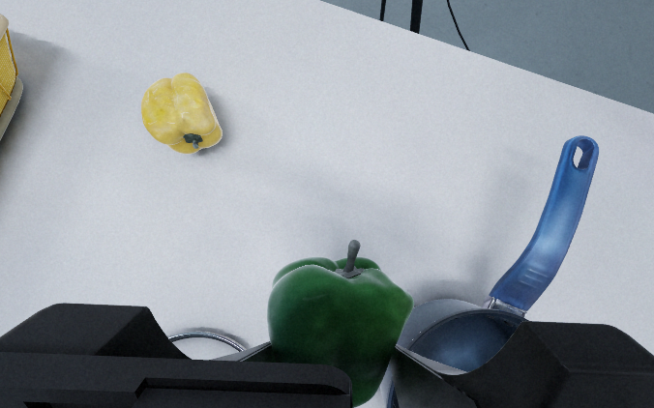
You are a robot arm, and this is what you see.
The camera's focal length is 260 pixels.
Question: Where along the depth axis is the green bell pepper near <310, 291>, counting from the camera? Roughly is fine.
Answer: 12 cm.

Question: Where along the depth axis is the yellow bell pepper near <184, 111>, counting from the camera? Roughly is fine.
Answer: 27 cm.

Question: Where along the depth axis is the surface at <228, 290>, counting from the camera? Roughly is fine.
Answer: 30 cm.

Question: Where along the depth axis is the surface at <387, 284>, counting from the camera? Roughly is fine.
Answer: 13 cm.

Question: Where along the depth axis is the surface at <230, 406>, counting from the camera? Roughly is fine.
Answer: 3 cm.

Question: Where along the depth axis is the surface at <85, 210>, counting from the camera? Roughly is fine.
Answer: 33 cm.

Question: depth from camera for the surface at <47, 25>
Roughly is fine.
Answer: 37 cm.

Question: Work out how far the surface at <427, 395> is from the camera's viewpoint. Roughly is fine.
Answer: 9 cm.

